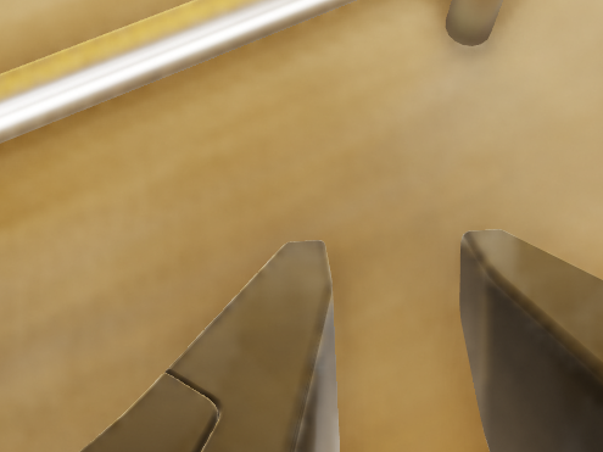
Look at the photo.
Input: Let me check the distance from the spot at <286, 291> to the spot at <570, 258>. Measure in inches. Leave out the unit.
Output: 3.3
Input: Range to the spot at <253, 20>? Measure in inches. Leave out the unit.
Output: 5.6
Input: What is the distance between the camera and the spot at <431, 126>? Measure in inches. Leave out the unit.
Output: 6.8
Input: What's the range from the camera to the spot at <286, 291>? Measure in inches. Leave out the unit.
Output: 3.7
Input: Estimate the distance that separates the spot at <305, 59> and the spot at <253, 20>. Measure in inches. Leave out the unit.
Output: 1.4
Input: At what distance from the camera does the spot at <570, 258> appear? Measure in inches. Leave out the unit.
Output: 6.5
Input: depth of the spot at <602, 128>
Measure in inches. Leave out the unit.
Output: 6.9
